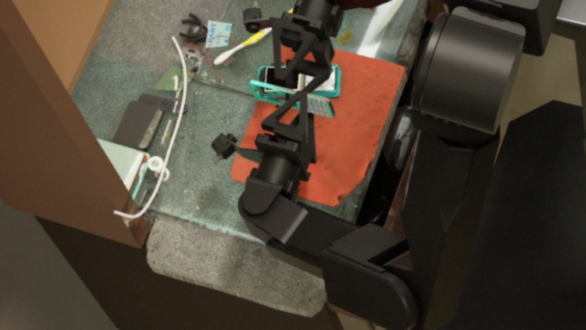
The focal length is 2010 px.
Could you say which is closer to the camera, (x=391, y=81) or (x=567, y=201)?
(x=391, y=81)

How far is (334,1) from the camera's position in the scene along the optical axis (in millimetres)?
2914

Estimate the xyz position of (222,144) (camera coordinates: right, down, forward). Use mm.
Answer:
(-100, -29, 2866)

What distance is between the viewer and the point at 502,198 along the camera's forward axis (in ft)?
11.453

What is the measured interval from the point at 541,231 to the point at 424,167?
1.054 m

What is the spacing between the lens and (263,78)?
306.0cm

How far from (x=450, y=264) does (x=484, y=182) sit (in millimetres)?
129

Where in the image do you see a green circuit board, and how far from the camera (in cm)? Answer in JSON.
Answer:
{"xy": [170, 81], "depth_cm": 310.6}

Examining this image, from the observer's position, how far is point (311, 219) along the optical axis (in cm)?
275.5

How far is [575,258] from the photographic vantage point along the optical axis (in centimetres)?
342.0

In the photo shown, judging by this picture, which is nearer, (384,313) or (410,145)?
(384,313)

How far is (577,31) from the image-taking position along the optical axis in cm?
244.5

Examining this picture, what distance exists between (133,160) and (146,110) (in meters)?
0.096

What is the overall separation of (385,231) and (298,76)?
0.451m

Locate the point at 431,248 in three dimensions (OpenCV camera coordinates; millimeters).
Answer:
(172, 104, 2491)

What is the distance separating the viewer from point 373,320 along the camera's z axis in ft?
8.586

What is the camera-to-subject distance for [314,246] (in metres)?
2.720

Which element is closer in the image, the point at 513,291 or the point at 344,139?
the point at 344,139
